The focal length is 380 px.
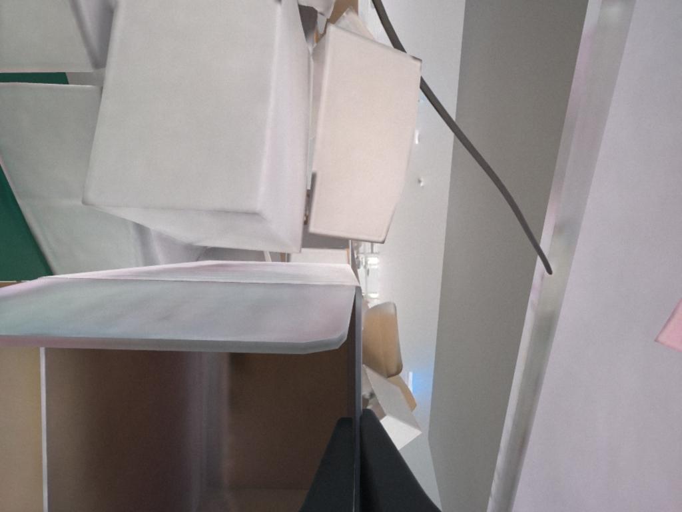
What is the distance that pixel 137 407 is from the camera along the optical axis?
12.0cm

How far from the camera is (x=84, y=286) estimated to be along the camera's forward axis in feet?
0.24

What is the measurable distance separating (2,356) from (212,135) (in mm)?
114

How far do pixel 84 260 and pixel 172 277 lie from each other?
19.3 cm

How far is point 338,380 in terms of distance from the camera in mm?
183

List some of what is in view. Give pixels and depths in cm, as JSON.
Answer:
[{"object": "white box", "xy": [222, 153], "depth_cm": 16.4}]

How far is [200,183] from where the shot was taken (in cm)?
16.2

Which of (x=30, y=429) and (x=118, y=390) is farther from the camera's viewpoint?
(x=118, y=390)

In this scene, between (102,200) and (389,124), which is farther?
(389,124)

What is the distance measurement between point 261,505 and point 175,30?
8.59 inches

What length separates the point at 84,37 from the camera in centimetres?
17.7

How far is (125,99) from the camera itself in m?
0.17

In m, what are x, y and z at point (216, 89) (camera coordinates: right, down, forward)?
(-0.055, -0.073, 0.168)

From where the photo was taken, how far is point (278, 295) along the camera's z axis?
7.1cm

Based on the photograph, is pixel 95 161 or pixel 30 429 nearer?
pixel 30 429

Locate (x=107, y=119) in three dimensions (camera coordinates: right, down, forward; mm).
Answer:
(-104, -61, 169)

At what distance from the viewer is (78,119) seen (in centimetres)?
18.5

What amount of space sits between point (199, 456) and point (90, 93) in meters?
0.17
